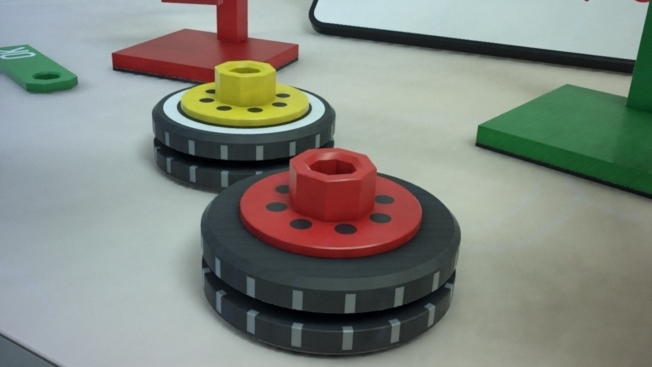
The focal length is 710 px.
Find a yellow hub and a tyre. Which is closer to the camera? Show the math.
Yellow hub: pixel (247, 90), depth ~ 26.8 cm
Tyre: pixel (426, 268), depth ~ 17.6 cm
Depths: 17.6 < 26.8
Answer: tyre
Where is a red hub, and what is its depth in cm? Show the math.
Pixel: (320, 219)
Edge pixels: (240, 203), (419, 203)
Span in pixels = 419 - 240 = 179 px
Actual span ~ 5.0 cm
Depth = focal length * actual span / span in pixels = 710 * 5.0 / 179 = 19.8 cm
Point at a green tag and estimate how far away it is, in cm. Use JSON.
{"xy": [21, 61], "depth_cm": 38.8}
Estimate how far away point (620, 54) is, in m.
0.437
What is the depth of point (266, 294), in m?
0.171
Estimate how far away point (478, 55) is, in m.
0.468
